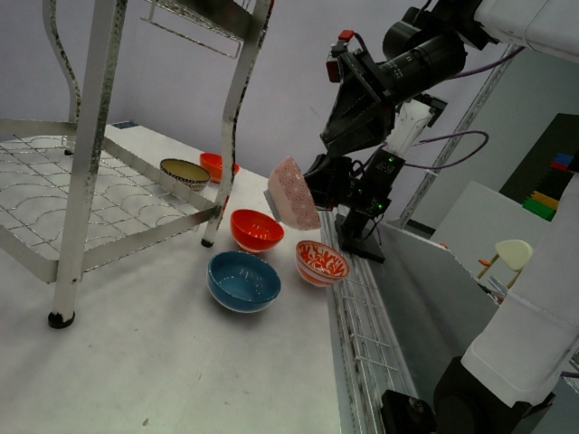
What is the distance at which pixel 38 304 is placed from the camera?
0.33m

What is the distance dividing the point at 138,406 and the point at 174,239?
295 mm

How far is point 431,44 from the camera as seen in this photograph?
0.37m

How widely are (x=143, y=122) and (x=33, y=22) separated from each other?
46.9 centimetres

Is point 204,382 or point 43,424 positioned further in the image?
point 204,382

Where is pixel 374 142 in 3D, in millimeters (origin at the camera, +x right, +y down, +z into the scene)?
(120, -104, 413)

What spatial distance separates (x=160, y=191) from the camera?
2.192 feet

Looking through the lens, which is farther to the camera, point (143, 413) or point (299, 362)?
point (299, 362)

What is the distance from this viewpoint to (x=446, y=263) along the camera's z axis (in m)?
1.03

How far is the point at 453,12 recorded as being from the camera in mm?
339

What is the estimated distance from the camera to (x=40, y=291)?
1.138 ft

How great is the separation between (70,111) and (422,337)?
0.85 m

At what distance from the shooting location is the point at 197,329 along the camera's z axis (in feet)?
1.27

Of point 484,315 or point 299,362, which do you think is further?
point 484,315

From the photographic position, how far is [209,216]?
0.53 meters

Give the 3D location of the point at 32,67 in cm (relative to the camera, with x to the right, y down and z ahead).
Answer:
(-54.9, -31.9, 62.9)

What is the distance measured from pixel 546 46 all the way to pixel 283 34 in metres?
0.82
